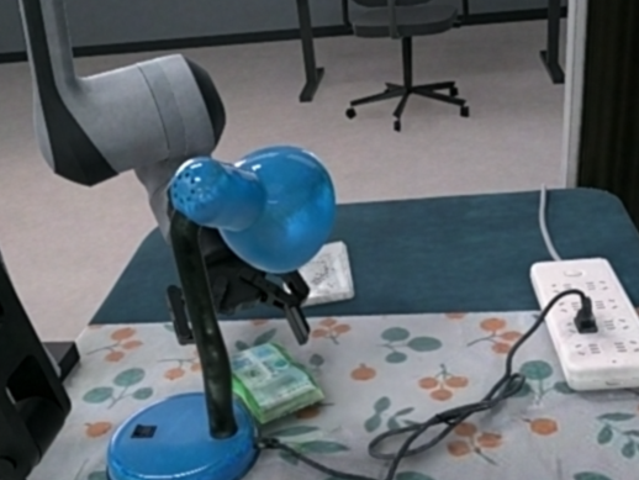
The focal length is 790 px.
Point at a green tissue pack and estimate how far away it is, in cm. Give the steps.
Location: (275, 376)
Endpoints: (236, 393), (301, 367)
Size in the image = sqrt((301 - 236)^2 + (393 - 367)^2) = 70 px
True size: about 7.1 cm
Distance = focal length * true size / size in the image = 790 * 7.1 / 70 = 80.1 cm
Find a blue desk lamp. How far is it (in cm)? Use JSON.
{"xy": [268, 211], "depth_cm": 67.3}
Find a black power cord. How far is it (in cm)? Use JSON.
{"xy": [486, 404], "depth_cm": 74.1}
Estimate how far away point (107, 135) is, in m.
0.747
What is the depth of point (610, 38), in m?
1.180
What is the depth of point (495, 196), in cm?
121.7
